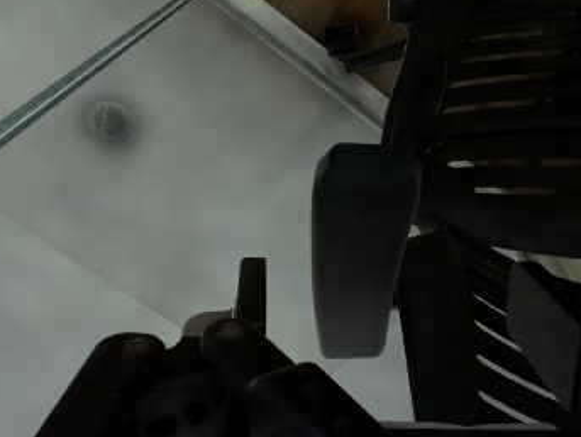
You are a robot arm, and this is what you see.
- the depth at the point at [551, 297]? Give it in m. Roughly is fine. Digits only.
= 0.14
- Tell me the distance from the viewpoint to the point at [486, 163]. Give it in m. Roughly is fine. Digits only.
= 1.10
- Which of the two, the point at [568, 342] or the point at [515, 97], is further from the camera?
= point at [515, 97]
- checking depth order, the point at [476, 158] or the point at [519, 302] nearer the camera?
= point at [519, 302]
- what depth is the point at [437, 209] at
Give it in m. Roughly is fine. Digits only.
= 0.60
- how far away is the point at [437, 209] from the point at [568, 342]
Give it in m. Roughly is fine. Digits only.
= 0.47
